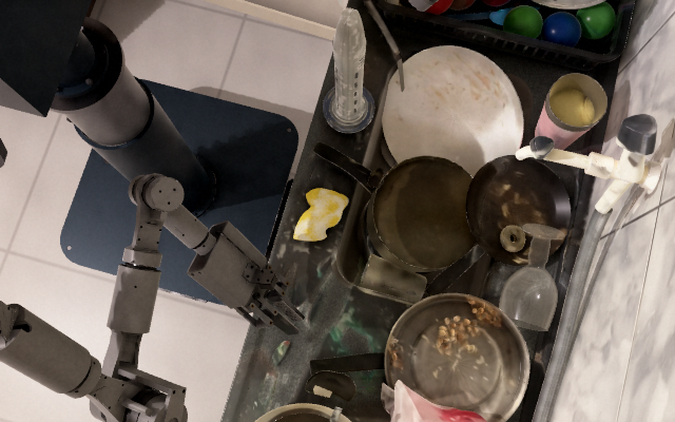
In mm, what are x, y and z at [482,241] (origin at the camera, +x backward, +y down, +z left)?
(-1212, 51, -244)

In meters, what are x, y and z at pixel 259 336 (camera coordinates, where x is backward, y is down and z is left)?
(-1.211, 0.210, 0.130)

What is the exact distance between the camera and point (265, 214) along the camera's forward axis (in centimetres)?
187.3

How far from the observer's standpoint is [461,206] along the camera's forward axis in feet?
4.062

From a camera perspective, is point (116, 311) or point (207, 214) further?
point (207, 214)

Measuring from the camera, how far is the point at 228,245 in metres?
1.081

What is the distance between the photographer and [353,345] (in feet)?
3.965

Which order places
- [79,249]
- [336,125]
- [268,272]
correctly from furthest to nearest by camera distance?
1. [79,249]
2. [336,125]
3. [268,272]

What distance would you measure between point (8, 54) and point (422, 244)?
0.698 metres

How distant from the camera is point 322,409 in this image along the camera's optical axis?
3.381 feet

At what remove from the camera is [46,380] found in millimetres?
812

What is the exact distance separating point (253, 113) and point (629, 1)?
1012mm

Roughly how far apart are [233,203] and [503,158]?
0.860m

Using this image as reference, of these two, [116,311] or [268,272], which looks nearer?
[116,311]

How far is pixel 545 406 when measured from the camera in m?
1.100

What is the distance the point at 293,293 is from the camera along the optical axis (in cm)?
122.9

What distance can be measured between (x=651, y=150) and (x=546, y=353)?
1.342ft
